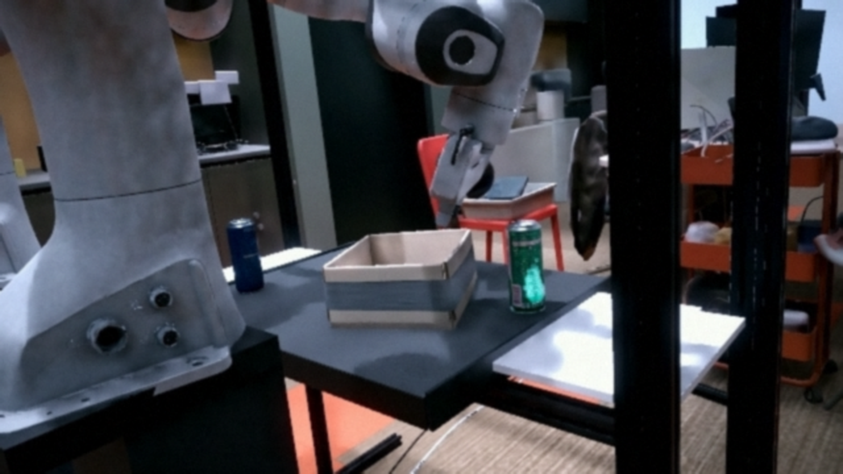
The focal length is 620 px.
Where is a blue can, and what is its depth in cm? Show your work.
Pixel: (249, 281)
Opposite edges: (239, 220), (251, 293)
Apparent size = sqrt((251 - 239)^2 + (293 - 220)^2) = 74 px
Physical size: about 13.9 cm
Depth = focal length * physical size / apparent size = 620 * 13.9 / 74 = 116.5 cm
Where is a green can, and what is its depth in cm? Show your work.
Pixel: (520, 298)
Opposite edges: (522, 219), (527, 314)
Apparent size = sqrt((527 - 522)^2 + (314 - 219)^2) = 95 px
Physical size: about 14.1 cm
Depth = focal length * physical size / apparent size = 620 * 14.1 / 95 = 92.0 cm
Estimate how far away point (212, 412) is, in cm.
49.7
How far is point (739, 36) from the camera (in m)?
0.786
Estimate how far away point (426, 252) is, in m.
1.088
